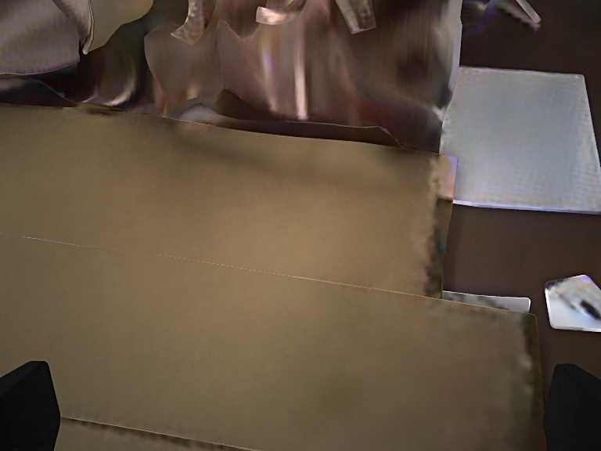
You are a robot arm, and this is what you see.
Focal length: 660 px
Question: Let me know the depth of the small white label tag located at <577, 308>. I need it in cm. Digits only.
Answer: 35.2

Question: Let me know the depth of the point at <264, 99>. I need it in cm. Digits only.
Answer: 40.8

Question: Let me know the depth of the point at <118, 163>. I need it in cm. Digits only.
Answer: 41.3

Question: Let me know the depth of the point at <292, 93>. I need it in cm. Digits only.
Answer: 41.2

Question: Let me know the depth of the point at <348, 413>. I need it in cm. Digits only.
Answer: 30.9

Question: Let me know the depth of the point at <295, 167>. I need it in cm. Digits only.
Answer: 40.6

